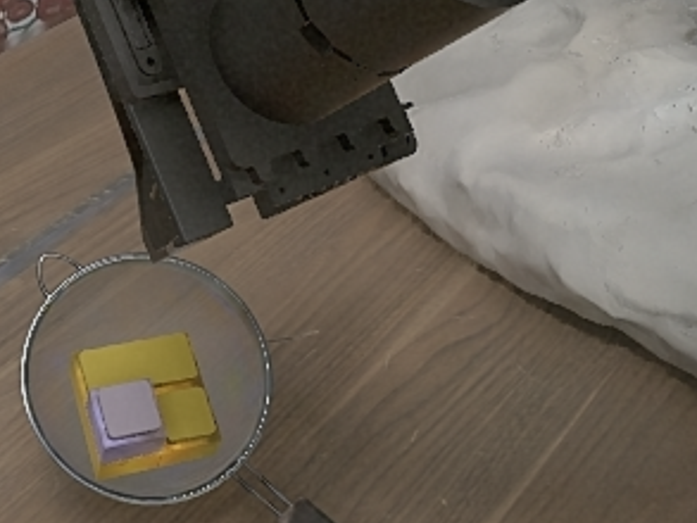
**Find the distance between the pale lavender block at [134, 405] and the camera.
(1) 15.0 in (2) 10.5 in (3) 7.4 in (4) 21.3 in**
(4) 21.3 in

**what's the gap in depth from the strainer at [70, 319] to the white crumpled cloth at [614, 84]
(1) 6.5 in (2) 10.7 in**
(1) 6.5 in

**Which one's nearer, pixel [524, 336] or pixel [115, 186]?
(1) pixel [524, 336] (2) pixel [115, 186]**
(1) pixel [524, 336]

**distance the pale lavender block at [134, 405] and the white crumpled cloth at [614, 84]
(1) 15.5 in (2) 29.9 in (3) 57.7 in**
(1) 15.5 in

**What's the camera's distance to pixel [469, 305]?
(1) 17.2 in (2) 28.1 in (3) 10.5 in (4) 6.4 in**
(2) 28.1 in

